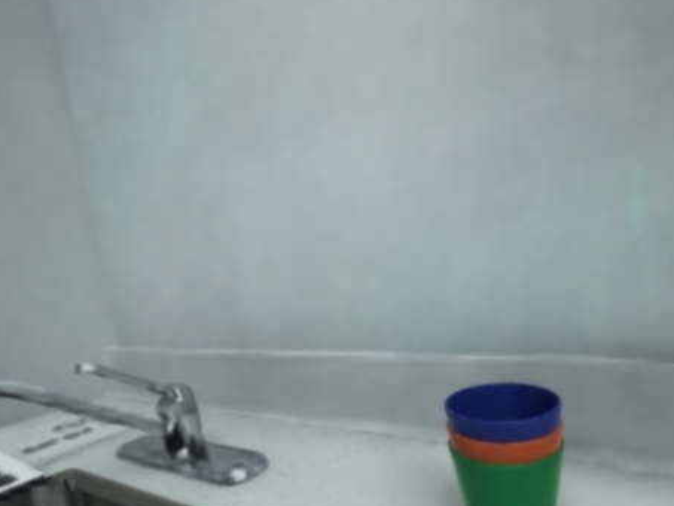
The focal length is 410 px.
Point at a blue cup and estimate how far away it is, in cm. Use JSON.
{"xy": [491, 404], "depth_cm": 32.4}
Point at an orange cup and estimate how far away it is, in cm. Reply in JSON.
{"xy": [528, 456], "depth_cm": 25.3}
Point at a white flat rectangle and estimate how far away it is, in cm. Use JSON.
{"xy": [58, 445], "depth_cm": 61.2}
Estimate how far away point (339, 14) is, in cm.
49.4
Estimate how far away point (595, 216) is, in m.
0.39
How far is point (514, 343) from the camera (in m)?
0.45
